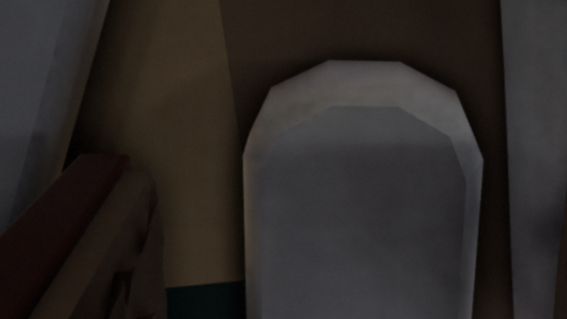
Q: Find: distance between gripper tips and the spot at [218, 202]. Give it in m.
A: 0.019
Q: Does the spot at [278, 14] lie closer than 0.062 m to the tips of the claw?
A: Yes.
